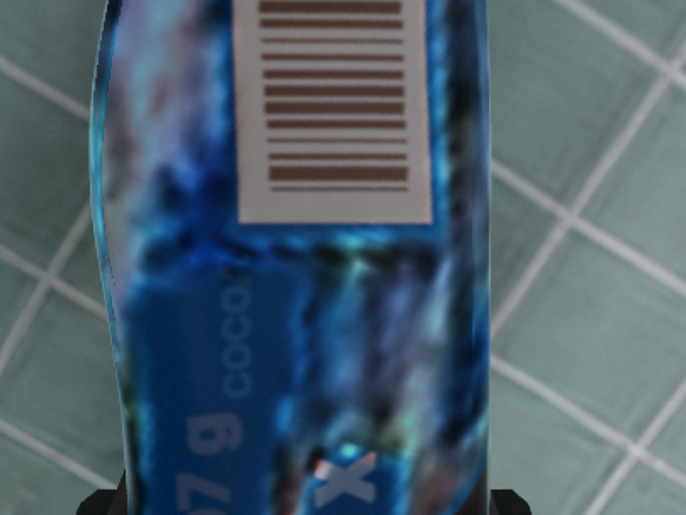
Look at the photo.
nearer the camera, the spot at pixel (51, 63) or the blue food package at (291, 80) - The blue food package at (291, 80)
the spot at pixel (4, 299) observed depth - 26.1 centimeters
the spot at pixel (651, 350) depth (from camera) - 26.7 centimeters
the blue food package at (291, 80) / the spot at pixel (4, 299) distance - 13.4 centimeters
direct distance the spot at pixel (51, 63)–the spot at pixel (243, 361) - 11.3 centimeters
